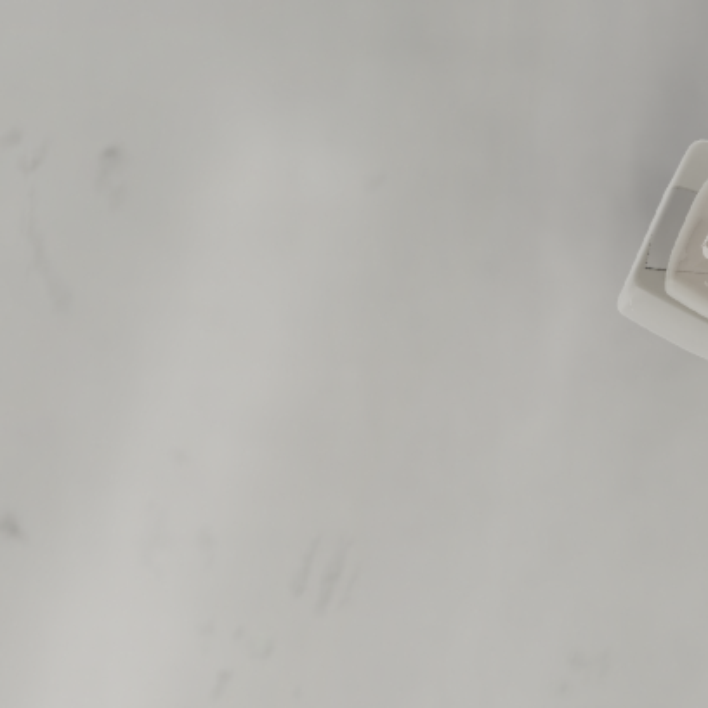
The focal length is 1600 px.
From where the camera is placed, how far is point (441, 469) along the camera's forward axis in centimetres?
21.5

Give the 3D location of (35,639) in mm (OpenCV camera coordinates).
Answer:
(-43, 39, 221)

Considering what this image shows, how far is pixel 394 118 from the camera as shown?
215 millimetres

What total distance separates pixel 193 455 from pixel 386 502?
27 mm

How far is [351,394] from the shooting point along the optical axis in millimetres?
216

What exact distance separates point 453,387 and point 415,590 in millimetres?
28

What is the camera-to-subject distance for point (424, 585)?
0.705ft

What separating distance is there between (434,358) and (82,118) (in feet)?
0.190

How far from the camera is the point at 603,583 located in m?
0.212

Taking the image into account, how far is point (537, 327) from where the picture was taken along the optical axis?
8.39 inches

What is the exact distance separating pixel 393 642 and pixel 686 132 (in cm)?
7.9

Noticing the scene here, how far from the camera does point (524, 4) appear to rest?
0.213 meters

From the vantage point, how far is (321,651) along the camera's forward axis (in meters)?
0.216

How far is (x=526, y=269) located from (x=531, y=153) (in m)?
0.016

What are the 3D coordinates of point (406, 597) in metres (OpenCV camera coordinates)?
(0.007, 0.033, 0.215)

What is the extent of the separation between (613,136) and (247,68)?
0.165 feet

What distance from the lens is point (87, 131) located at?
0.721ft

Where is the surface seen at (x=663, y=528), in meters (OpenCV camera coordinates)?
(0.041, 0.023, 0.211)
